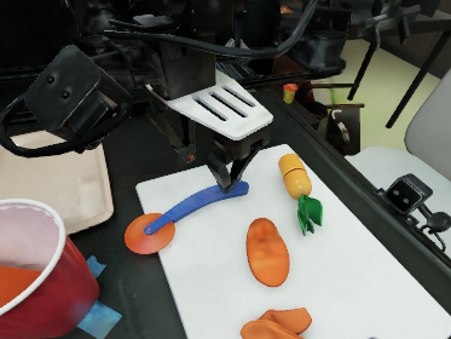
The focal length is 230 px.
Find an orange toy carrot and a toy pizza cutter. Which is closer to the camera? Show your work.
Orange toy carrot: pixel (299, 179), depth ≈ 33.4 cm
Toy pizza cutter: pixel (155, 239), depth ≈ 28.8 cm
Compare the depths: 28.8 < 33.4
Closer to the camera: toy pizza cutter
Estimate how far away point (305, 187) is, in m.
0.332
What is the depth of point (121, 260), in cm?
28.0
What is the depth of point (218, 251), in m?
0.296
